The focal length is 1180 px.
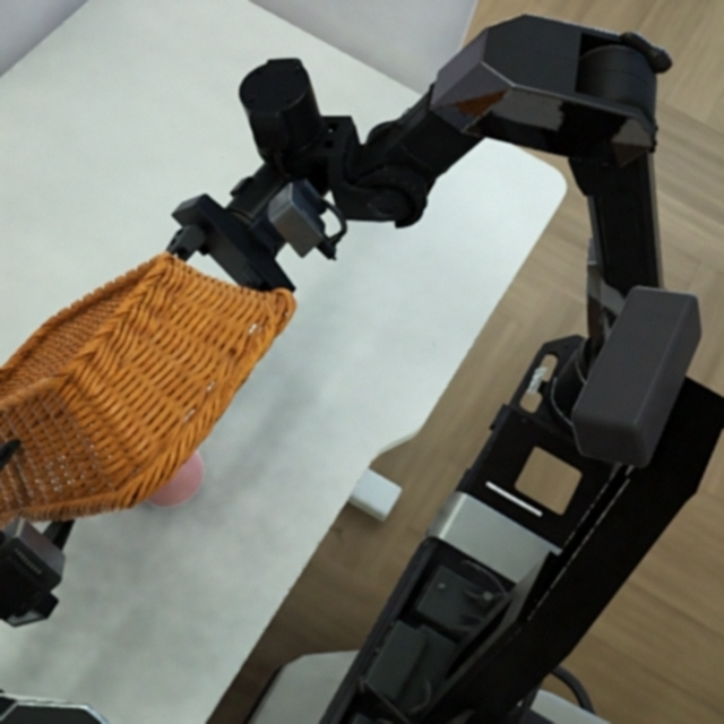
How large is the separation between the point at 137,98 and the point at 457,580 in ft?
2.094

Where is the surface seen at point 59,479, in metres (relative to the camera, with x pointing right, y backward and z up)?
(-0.203, -0.793, -0.079)

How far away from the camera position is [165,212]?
124.2cm

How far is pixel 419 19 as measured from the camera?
136.0cm

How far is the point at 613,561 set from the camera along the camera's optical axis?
2.228 feet

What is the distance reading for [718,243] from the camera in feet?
7.790

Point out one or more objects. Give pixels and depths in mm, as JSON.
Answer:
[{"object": "orange-brown wicker basket", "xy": [129, 333], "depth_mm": 759}]

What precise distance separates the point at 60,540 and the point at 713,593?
4.694ft

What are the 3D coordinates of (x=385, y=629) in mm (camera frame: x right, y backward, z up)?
(21, -1061, -240)

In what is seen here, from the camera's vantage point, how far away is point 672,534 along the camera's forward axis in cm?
201.9

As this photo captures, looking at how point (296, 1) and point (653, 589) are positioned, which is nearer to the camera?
point (296, 1)

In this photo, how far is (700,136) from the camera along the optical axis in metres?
2.520

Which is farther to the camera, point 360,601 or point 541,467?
point 541,467

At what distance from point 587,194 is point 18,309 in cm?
57.1

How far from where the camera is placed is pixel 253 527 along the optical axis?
1081mm

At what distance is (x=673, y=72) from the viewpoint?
260.6cm

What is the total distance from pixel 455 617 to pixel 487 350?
1.102m
